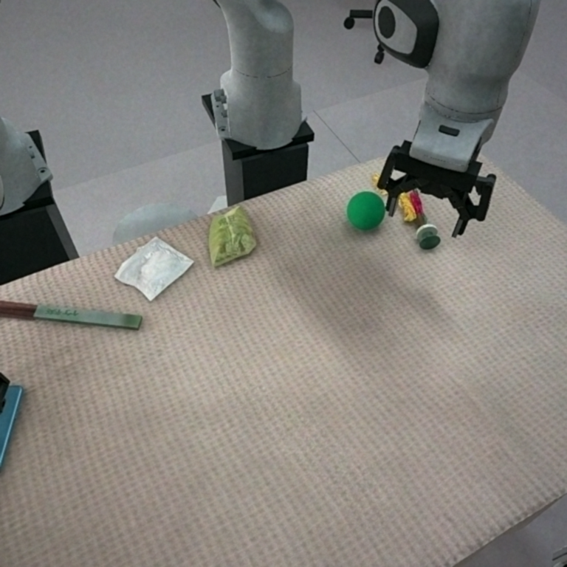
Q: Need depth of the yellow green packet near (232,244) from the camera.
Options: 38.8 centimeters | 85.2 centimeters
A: 85.2 centimeters
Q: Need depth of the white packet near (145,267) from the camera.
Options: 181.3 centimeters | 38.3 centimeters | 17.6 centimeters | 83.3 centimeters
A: 83.3 centimeters
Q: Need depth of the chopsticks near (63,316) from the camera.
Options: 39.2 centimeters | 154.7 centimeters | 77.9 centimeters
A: 77.9 centimeters
